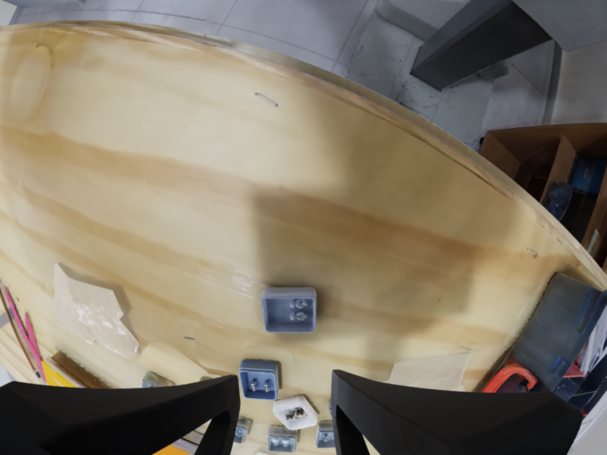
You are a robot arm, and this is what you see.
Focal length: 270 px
- Looking at the image, how far left or right of the fingertips is the pink strip at (34, 352), in cm? No need to be exact. Answer in a sentence.
- Relative to the jaws, the side-to-side position of the pink strip at (34, 352) is 26 centimeters to the left.
- What two moves in the plane at right angles to the fingers would put the TCP in line with the earring box at (282, 305), in cm? No need to be exact. Answer in a sentence.
- The sideways and vertical offset from the gripper's axis to the earring box at (282, 305) is 0 centimeters to the left and 2 centimeters up.
- What move in the plane perpendicular to the gripper's axis makes the tool tip face the spot at pixel (275, 172) head-on, in cm? No need to be exact. Answer in a sentence.
- The alignment correction needed for the spot at pixel (275, 172) in the gripper frame is 1 centimeter to the left and 8 centimeters up.
- Is the spot at pixel (101, 236) still farther away than 5 centimeters along the line the tool tip is pointing? Yes or no?
- No.
- So is the spot at pixel (60, 205) closer to the fingertips, or the white box at (292, 413)? Answer in a sentence.
- Of the spot at pixel (60, 205) and the white box at (292, 413), the one with less distance to the fingertips is the white box at (292, 413).
